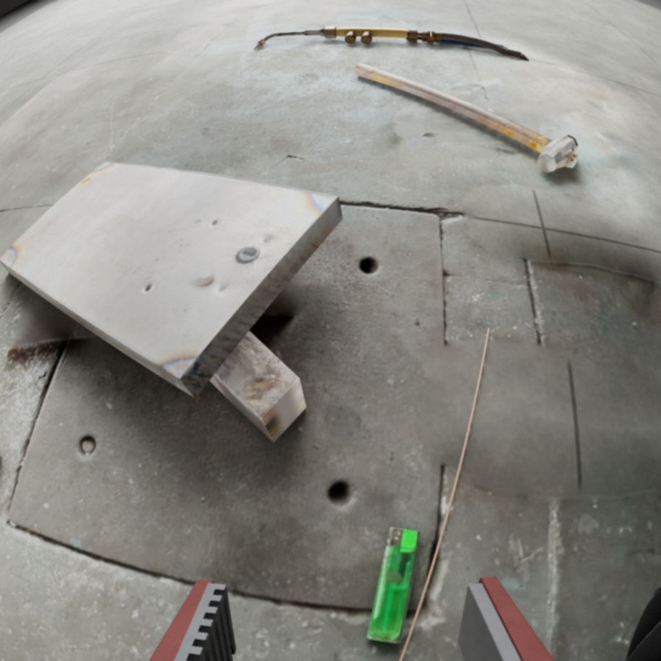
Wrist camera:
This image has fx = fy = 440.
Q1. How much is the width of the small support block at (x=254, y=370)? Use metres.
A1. I'd say 0.071 metres.

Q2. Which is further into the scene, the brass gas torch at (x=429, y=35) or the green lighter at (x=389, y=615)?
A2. The more distant is the brass gas torch.

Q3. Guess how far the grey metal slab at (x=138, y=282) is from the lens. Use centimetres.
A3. It's roughly 33.5 centimetres from the lens.

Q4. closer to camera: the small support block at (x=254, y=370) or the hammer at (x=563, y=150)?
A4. Looks like the small support block.

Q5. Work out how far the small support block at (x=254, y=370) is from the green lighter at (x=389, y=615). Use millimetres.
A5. Close to 192 millimetres.

